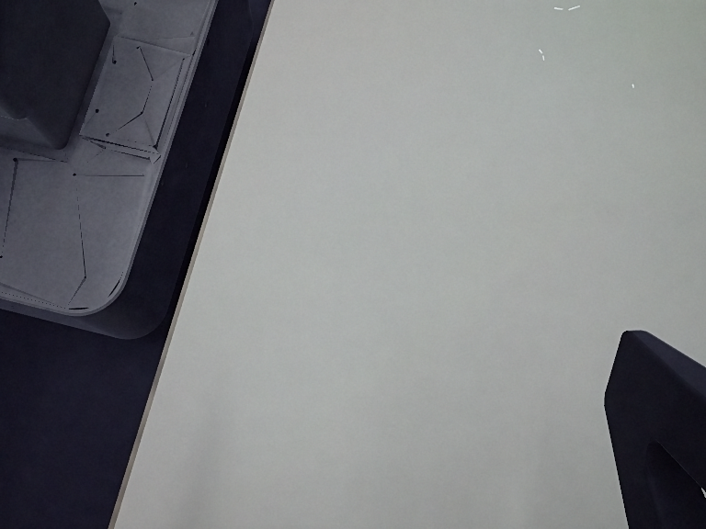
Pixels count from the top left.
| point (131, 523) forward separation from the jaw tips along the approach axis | 5.0 cm |
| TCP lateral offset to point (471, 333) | right: 4.4 cm |
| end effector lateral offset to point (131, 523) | left: 5.5 cm |
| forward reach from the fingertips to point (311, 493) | 5.7 cm |
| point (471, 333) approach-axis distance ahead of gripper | 9.3 cm |
